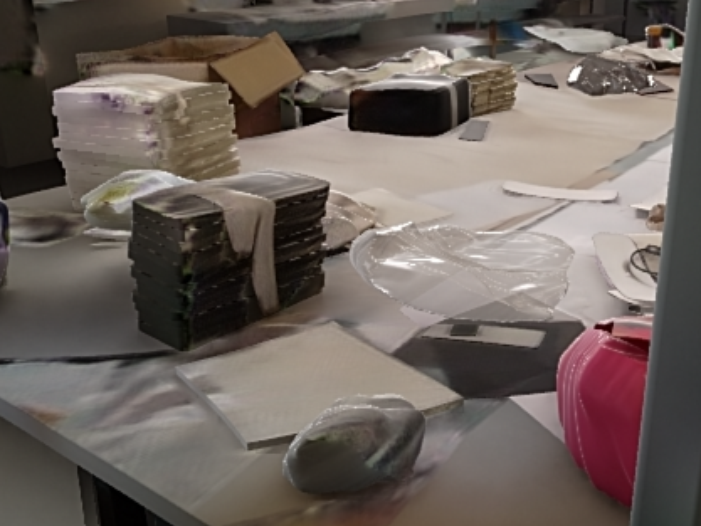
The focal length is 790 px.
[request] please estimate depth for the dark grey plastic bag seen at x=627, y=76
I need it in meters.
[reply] 2.70
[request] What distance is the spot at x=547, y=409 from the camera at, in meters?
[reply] 0.91
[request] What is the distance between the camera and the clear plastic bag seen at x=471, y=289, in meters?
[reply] 1.10
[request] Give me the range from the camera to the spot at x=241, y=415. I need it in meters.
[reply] 0.93
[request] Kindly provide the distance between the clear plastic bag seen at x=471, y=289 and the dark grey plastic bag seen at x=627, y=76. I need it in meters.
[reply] 1.93
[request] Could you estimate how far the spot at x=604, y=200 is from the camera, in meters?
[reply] 1.61
